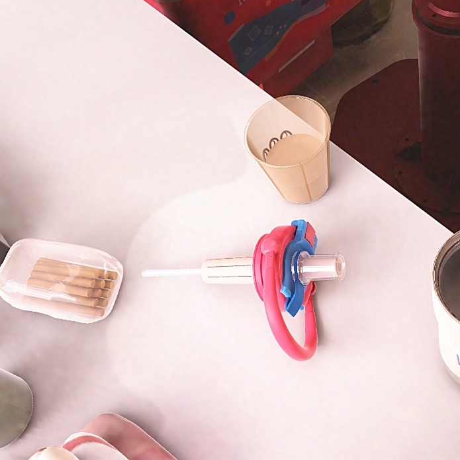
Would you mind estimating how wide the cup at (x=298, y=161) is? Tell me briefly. Probably around 8.7 centimetres.
